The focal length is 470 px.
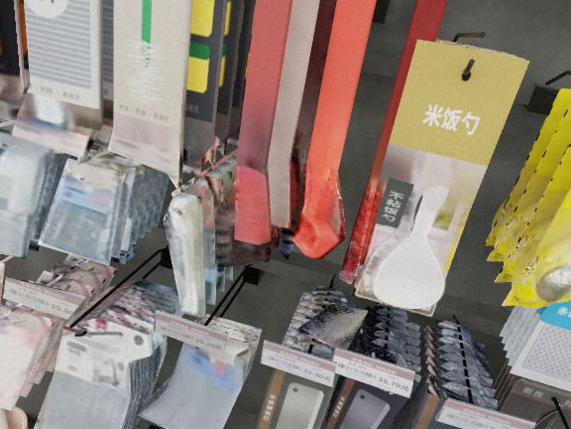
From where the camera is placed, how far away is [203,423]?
79.6 cm

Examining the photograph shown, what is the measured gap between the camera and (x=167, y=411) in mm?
812

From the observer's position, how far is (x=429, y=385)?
0.699 metres

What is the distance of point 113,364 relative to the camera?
29.10 inches

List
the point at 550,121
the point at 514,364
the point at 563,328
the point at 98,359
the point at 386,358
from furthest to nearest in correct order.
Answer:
the point at 98,359 → the point at 386,358 → the point at 514,364 → the point at 563,328 → the point at 550,121

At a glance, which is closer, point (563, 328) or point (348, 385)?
point (563, 328)

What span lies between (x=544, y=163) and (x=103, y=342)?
649 millimetres

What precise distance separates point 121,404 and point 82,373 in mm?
81

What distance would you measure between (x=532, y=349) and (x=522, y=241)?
0.172 meters

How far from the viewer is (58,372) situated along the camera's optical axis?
0.785 metres

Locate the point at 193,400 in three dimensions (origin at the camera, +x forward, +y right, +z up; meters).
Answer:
(0.781, -0.153, -0.309)

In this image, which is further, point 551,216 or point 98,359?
point 98,359

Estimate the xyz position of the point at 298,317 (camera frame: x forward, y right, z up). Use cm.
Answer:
(75.6, 2.1, -16.4)

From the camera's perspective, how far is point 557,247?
1.489 feet

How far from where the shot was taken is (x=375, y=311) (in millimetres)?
847

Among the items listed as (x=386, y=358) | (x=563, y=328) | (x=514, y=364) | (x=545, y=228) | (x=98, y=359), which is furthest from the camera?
(x=98, y=359)

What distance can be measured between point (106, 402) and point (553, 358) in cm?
67.4

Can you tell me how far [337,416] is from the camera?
78.2 cm

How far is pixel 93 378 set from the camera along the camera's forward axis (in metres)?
0.766

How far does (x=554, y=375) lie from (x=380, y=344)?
0.236 m

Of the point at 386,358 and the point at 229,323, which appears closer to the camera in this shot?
the point at 386,358

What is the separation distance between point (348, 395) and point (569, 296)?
0.369 meters

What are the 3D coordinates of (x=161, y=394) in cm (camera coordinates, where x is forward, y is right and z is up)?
(79.9, -21.2, -30.7)
